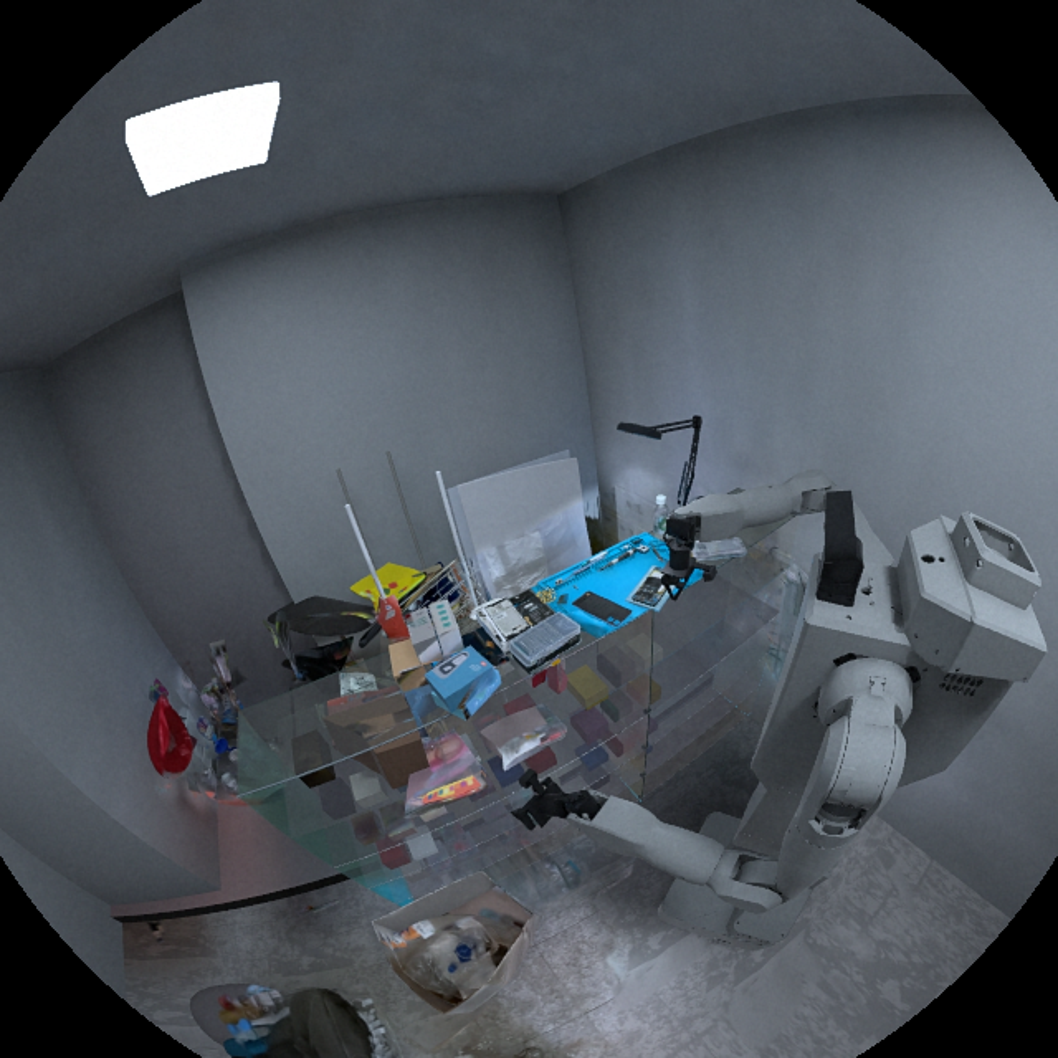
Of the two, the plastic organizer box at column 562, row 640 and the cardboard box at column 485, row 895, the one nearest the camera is the plastic organizer box.
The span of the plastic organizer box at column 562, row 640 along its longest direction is eighteen centimetres.
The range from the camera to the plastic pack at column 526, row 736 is one hundred seven centimetres.
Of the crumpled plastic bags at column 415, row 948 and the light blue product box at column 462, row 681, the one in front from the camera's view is the light blue product box.
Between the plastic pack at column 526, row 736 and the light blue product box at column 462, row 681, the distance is thirty-two centimetres.
